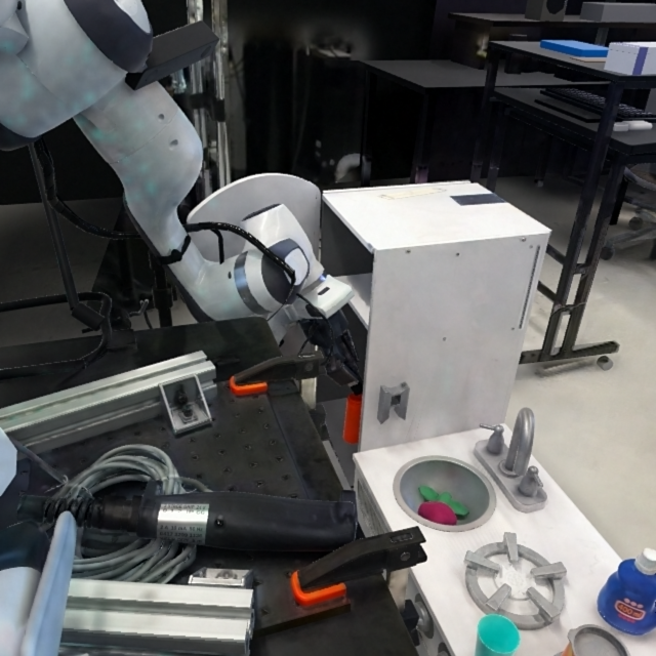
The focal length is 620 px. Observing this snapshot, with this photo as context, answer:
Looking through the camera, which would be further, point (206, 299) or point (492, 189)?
point (492, 189)

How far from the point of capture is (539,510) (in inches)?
38.15

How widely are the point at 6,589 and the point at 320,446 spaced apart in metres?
0.350

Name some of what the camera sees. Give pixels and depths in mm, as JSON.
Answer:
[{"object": "gray sink bowl", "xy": [449, 472], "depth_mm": 1061}, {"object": "blue detergent bottle", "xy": [627, 591], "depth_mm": 762}, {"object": "coiled gray cable", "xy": [90, 475], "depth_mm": 535}, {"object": "tap spout", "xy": [518, 463], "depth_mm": 901}]

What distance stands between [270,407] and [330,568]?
22.9 centimetres

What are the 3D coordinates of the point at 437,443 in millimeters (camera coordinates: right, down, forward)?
(194, 205, 1097)

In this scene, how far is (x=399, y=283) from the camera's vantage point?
91.4 cm

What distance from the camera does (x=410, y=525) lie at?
0.935m

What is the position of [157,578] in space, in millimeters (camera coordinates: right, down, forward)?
(-129, 190, 466)

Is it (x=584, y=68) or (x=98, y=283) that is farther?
(x=98, y=283)

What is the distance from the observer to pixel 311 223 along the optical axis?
3.573ft

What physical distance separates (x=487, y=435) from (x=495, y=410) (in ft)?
0.155

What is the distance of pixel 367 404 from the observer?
1.019 m

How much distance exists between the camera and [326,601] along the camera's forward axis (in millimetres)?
462

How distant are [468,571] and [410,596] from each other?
106 mm

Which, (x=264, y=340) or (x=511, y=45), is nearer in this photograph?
(x=264, y=340)

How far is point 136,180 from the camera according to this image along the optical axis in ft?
2.411

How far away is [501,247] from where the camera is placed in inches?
36.98
